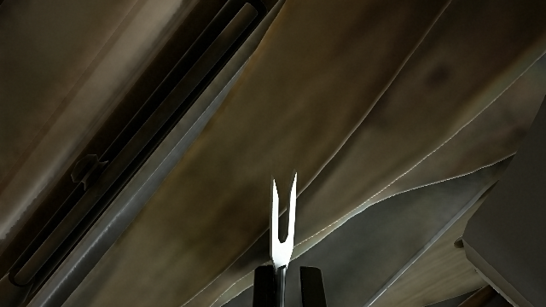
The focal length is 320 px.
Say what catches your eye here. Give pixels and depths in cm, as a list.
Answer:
- skewer (284, 255): 8.1 cm

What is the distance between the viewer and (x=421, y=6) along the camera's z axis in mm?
71

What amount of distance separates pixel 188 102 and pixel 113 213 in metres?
0.048

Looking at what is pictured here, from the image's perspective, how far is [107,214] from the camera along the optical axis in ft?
0.295

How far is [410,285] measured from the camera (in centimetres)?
14.2

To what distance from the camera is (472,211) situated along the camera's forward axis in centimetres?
12.2

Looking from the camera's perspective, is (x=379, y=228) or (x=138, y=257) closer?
(x=138, y=257)

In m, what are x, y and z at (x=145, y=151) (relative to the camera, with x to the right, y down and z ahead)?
(-0.049, -0.001, 0.122)

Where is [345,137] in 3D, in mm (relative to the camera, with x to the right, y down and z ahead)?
(19, -4, 82)

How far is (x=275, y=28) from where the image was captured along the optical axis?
2.83 inches

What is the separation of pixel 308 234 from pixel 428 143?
0.046m

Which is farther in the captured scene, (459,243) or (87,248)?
(459,243)

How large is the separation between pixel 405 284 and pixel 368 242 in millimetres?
27

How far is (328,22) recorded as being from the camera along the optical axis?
0.235 feet

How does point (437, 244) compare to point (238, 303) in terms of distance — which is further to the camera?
point (238, 303)

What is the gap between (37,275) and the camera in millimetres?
130

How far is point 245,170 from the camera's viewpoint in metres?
0.086

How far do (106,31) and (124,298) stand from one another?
9.6cm
